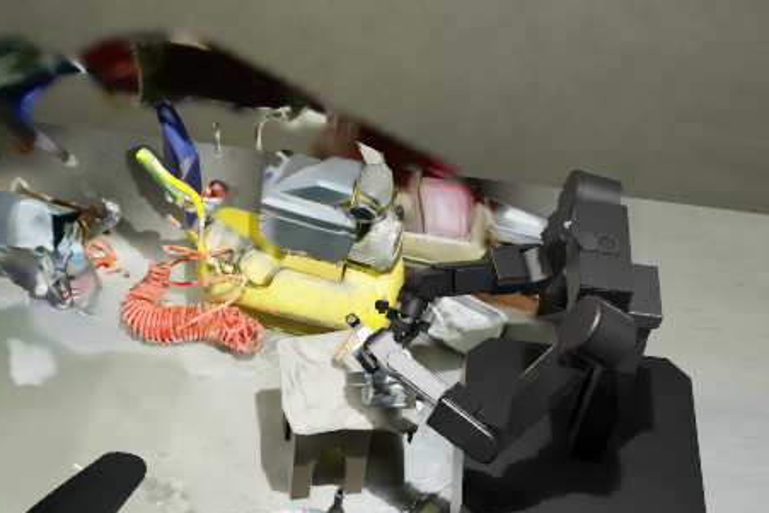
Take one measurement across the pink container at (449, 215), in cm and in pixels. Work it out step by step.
Real span ~ 15.7 cm
Opposite edges: (417, 202), (470, 208)
Span in the image = sqrt((470 - 417)**2 + (208 - 202)**2) = 53 px
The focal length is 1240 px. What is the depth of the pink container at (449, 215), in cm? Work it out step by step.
Distance from the camera = focal length * real span / span in the image = 1240 * 15.7 / 53 = 367.3 cm
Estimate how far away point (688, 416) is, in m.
3.222
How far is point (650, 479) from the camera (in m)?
3.084
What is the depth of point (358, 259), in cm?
326.5
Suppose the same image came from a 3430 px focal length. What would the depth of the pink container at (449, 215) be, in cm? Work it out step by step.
Distance from the camera = focal length * real span / span in the image = 3430 * 15.7 / 53 = 1016.1 cm
